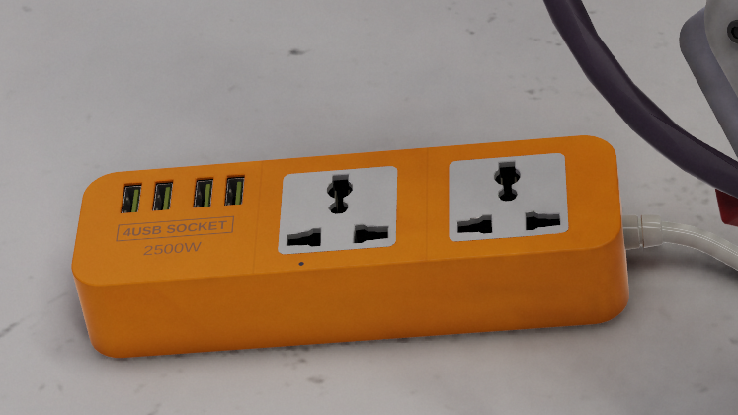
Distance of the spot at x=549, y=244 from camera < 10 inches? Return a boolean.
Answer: false
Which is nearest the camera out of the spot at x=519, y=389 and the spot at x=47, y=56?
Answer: the spot at x=519, y=389
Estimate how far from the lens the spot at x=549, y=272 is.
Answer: about 27.0 inches
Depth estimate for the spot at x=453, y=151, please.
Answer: about 28.2 inches
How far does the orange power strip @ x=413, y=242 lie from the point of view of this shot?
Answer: about 27.2 inches
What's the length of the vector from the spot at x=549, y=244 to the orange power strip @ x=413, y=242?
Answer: about 1.6 inches
